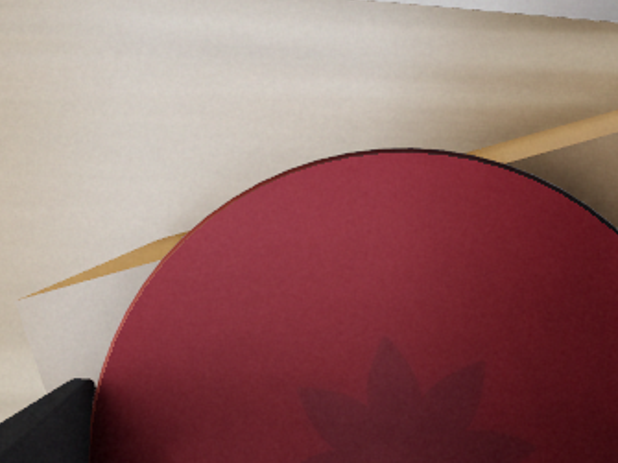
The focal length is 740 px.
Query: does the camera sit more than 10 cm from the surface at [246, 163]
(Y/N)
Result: Y
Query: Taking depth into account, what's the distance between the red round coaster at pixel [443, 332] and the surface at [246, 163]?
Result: ~12.2 cm
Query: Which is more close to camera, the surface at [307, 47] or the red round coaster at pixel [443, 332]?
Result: the red round coaster at pixel [443, 332]
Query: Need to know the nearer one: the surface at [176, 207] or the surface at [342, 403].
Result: the surface at [342, 403]
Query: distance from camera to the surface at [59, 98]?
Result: ~22.1 cm
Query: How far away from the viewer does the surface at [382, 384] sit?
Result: ~10.7 cm
